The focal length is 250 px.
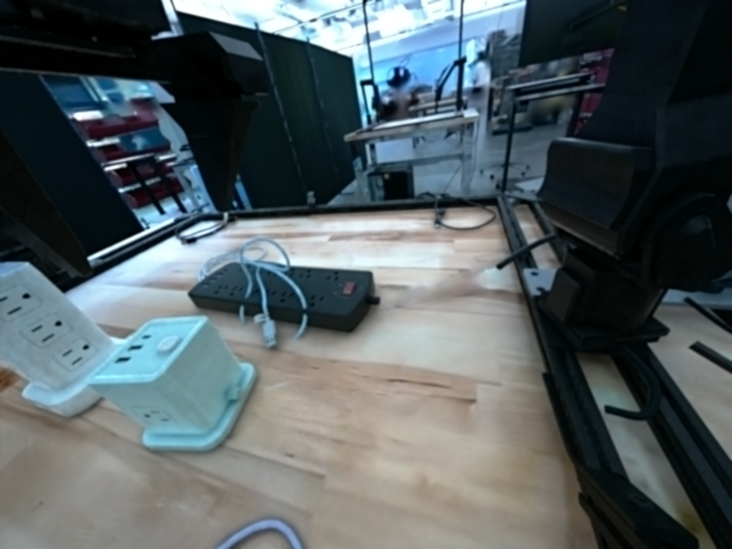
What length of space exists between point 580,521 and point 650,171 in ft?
0.651

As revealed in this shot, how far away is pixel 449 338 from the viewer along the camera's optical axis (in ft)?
0.895

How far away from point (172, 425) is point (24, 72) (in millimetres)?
249

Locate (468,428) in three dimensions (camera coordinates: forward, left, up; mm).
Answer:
(199, -80, -121)

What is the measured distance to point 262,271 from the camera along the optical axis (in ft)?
1.314

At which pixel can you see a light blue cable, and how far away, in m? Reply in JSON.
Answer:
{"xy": [268, 333], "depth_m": 0.302}

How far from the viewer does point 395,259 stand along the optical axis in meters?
0.427

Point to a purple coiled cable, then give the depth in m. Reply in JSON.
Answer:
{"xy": [294, 542], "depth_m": 0.158}

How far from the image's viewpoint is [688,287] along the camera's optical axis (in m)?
0.153

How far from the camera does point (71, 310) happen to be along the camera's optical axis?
0.267 m

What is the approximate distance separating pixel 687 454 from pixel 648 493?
0.107 ft

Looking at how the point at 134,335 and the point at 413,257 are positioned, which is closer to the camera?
the point at 134,335

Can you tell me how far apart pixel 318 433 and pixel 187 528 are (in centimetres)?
10.1

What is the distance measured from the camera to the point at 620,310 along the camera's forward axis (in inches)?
7.50

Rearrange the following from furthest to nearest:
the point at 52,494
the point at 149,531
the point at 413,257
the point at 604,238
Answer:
the point at 413,257
the point at 52,494
the point at 149,531
the point at 604,238

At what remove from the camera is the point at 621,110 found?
0.140 metres

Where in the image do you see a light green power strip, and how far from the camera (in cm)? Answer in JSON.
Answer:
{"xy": [167, 386], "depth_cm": 18.3}

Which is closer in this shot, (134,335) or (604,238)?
(604,238)

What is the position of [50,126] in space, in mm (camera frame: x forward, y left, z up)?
(1042, 1295, 609)

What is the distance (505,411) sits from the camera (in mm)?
205
